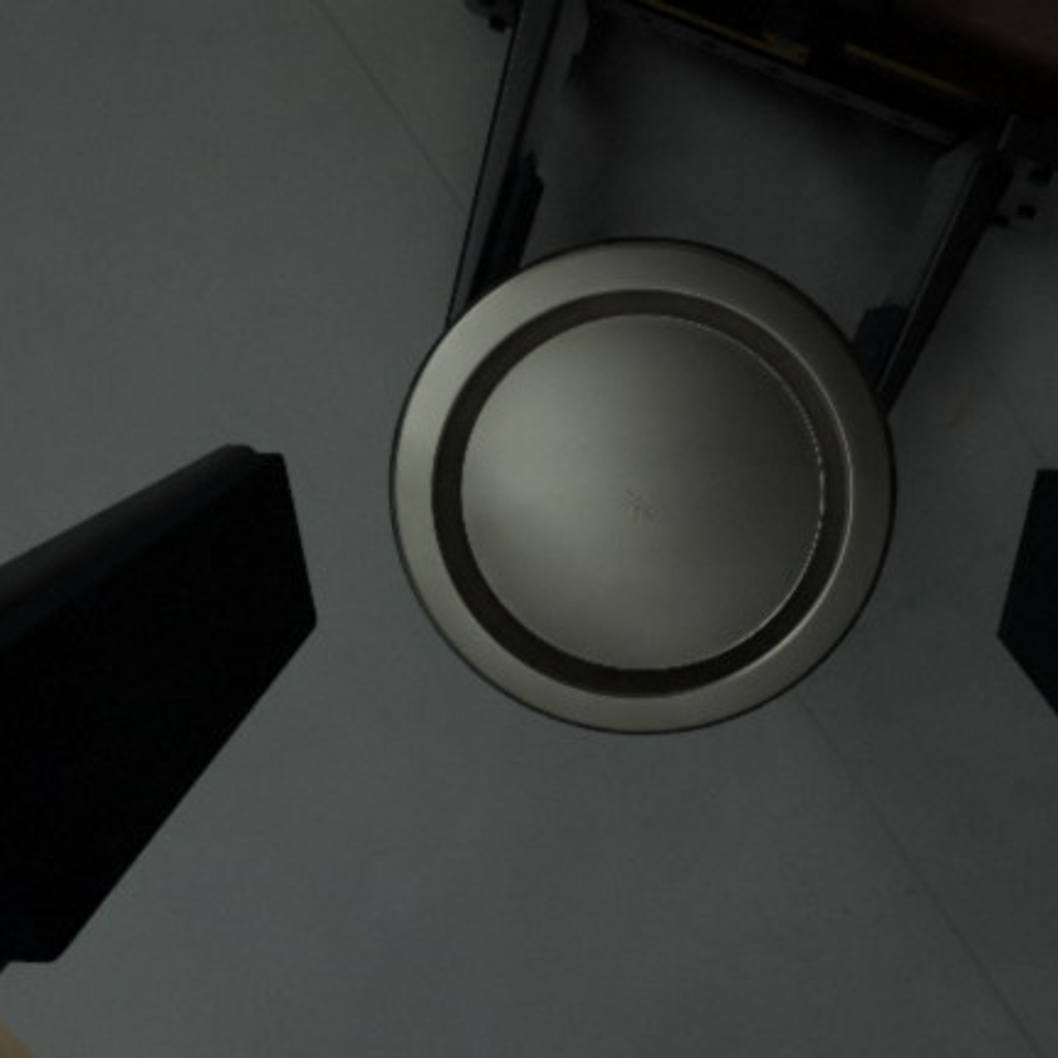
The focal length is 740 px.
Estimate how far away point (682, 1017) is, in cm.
25.5
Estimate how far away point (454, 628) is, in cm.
10.7
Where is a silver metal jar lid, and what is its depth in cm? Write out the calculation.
Position in the image: (684, 415)
Endpoints: (390, 486), (895, 486)
Span in the image = 895 − 390 = 505 px
Actual span ≈ 6.9 cm
Distance from the camera = focal length × actual span / span in the image = 740 × 6.9 / 505 = 10.1 cm
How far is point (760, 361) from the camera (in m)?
0.100
